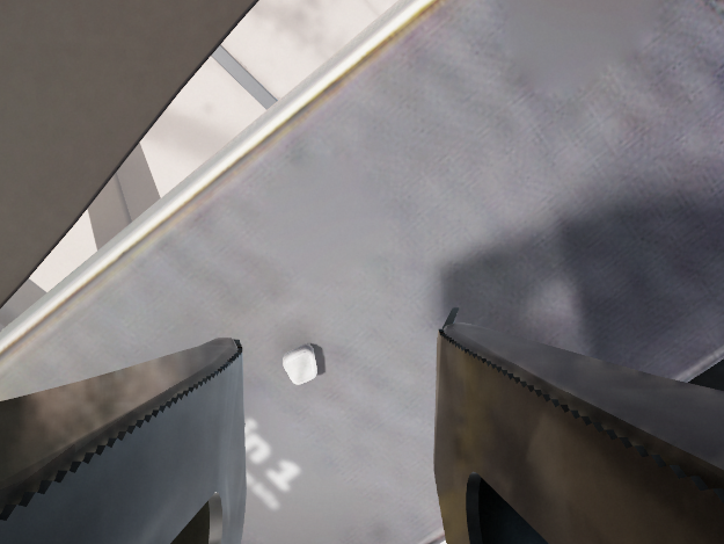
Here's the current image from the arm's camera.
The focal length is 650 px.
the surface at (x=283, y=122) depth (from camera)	111 millimeters.
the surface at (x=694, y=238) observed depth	125 millimeters.
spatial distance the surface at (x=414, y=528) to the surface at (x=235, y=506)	91 millimeters.
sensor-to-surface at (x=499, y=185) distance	118 millimeters.
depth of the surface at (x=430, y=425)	135 millimeters.
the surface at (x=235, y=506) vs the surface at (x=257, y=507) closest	The surface at (x=235, y=506).
